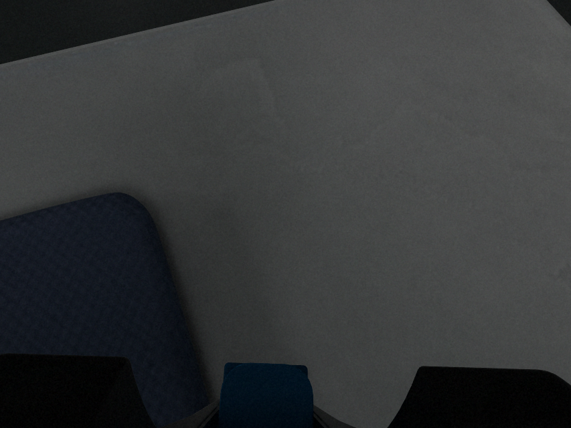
[request] What distance separates point (229,124) from the camera?
(a) 13 cm
(b) 27 cm
(c) 19 cm
[reply] (b)
[request] Give me the range from the camera to point (567,267).
(a) 26 cm
(b) 16 cm
[reply] (a)
[request] is point (379,412) nearer to camera compared to point (34,81)
(a) Yes
(b) No
[reply] (a)
[request] Give an estimate of the distance between point (562,342) and point (258,94).
(a) 15 cm
(b) 9 cm
(c) 5 cm
(d) 26 cm
[reply] (d)
[request] Which of point (258,94) and point (204,291) is at the front, depth-wise?
(a) point (204,291)
(b) point (258,94)
[reply] (a)
[request] quick q: point (562,342) under 30 cm from the cam?
(a) No
(b) Yes
[reply] (b)
